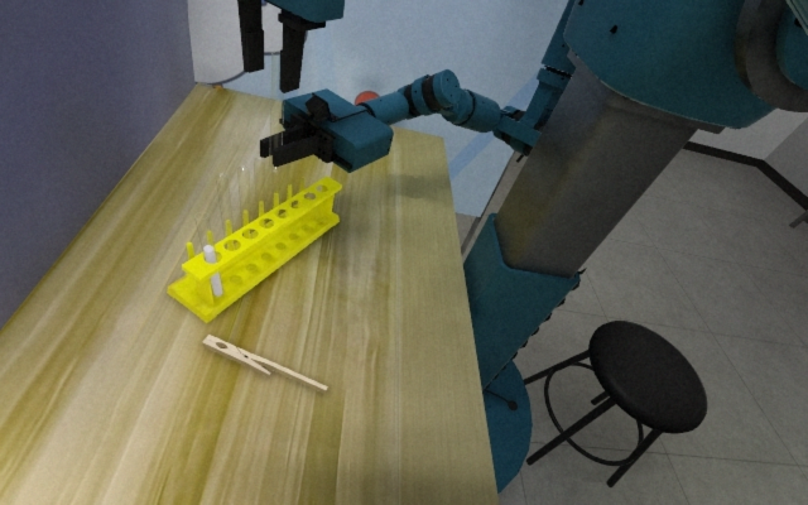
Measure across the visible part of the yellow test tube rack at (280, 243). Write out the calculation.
True span ≈ 30.4 cm
Opposite edges: (176, 299), (332, 179)
Span in the image = √((332 - 176)² + (299 - 179)²) = 197 px
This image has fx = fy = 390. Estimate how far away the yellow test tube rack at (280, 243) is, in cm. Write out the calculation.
Distance = focal length · true span / span in the image = 390 · 30.4 / 197 = 60.2 cm
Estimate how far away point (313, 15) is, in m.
0.338
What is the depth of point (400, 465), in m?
0.479
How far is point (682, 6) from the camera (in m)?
0.324
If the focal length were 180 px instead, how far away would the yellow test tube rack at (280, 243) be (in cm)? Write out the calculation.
Distance = focal length · true span / span in the image = 180 · 30.4 / 197 = 27.8 cm
